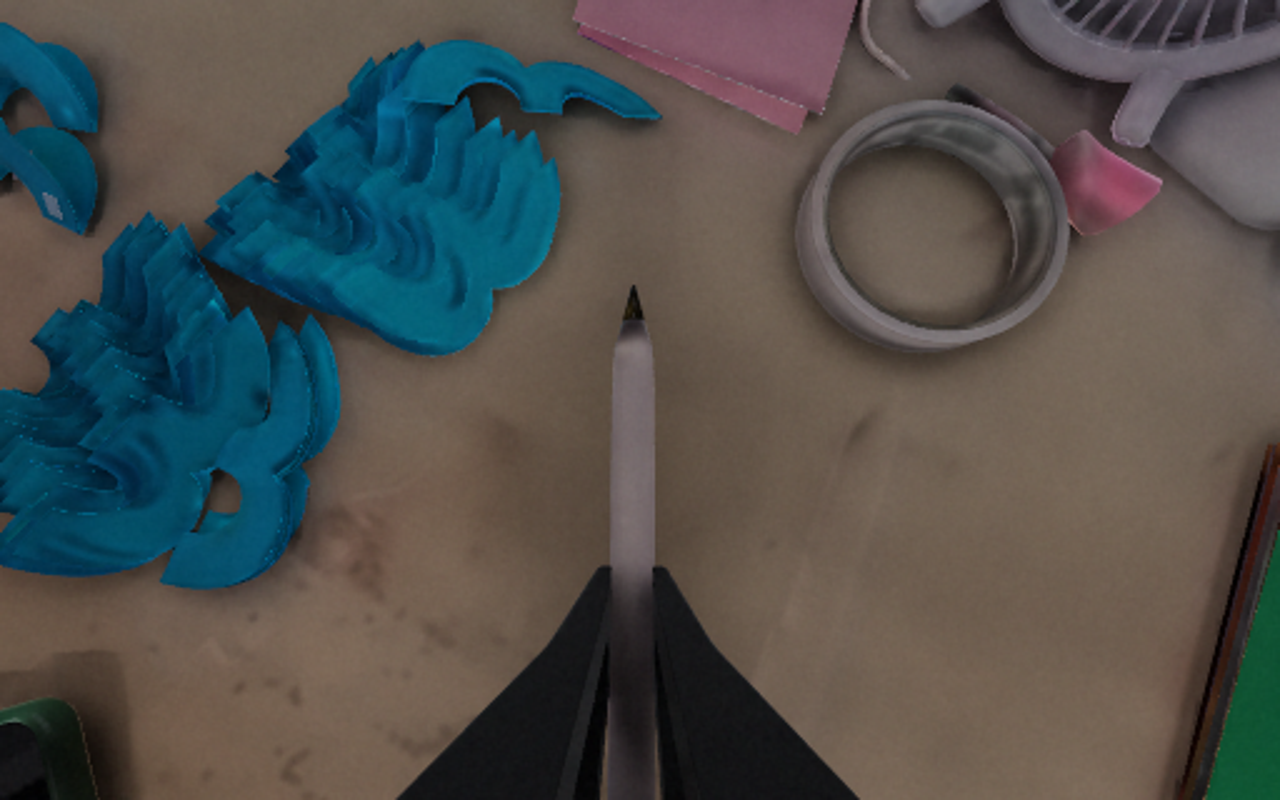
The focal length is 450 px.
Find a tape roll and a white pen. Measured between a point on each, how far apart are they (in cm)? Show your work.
Tape roll: pixel (1048, 248), depth ≈ 15.9 cm
White pen: pixel (631, 451), depth ≈ 10.4 cm
Offset across the image ≈ 16.2 cm
Depth offset = 15.9 - 10.4 = 5.5 cm
Straight-line distance = √(offset across the image² + depth offset²) = √(16.2² + 5.5²) = 17.1 cm
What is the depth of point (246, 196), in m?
0.167
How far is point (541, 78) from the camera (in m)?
0.177
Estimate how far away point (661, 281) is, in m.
0.176
